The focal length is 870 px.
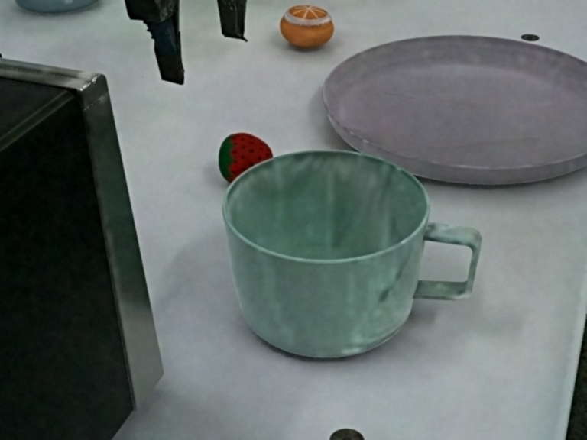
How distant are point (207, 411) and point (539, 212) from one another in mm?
307

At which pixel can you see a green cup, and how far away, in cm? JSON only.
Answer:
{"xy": [328, 254], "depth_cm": 61.2}

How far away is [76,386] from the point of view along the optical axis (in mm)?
416

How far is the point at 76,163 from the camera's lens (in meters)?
0.380

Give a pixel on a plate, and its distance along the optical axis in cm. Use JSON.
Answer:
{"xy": [455, 85], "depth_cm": 83.4}

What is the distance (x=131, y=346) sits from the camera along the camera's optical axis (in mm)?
459

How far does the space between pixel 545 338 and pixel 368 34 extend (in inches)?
19.77

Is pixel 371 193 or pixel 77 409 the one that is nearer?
pixel 77 409

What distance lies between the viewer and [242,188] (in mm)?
557

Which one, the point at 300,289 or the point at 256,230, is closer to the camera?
the point at 300,289

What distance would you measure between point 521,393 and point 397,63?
45.4 cm

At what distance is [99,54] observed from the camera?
92.6 centimetres

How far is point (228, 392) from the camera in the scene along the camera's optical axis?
510 millimetres

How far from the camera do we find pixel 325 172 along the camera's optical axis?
0.585m

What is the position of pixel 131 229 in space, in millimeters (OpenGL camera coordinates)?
(-80, -5, -435)

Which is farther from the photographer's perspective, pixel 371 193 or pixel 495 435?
pixel 371 193

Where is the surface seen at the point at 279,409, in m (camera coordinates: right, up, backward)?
(-0.008, -0.108, -0.497)

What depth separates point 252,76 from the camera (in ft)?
2.864

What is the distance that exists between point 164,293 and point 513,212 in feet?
0.880
